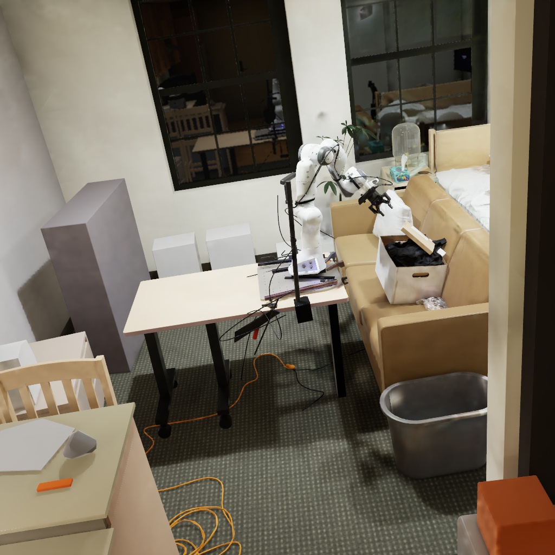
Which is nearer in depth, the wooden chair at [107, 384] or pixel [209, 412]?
wooden chair at [107, 384]
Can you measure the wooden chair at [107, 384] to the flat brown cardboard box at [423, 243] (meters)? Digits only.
2.04
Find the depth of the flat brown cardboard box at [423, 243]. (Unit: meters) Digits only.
3.52
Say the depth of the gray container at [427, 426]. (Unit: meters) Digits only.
2.77
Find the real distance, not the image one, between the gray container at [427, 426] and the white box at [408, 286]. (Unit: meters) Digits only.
1.01
